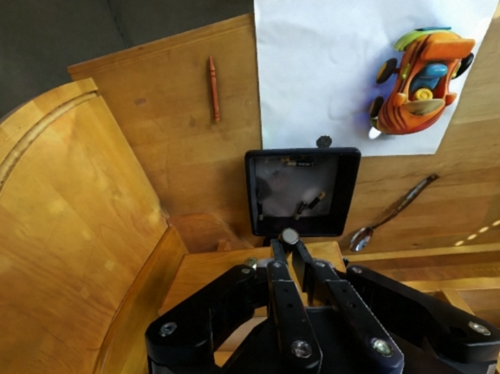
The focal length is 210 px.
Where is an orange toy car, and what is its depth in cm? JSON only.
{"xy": [416, 92], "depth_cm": 26.2}
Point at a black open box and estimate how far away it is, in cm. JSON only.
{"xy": [262, 183], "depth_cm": 39.5}
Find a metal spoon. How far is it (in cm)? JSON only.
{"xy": [360, 239], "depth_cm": 45.4}
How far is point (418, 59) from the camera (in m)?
0.240
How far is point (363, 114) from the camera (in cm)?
32.0
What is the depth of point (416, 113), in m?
0.264
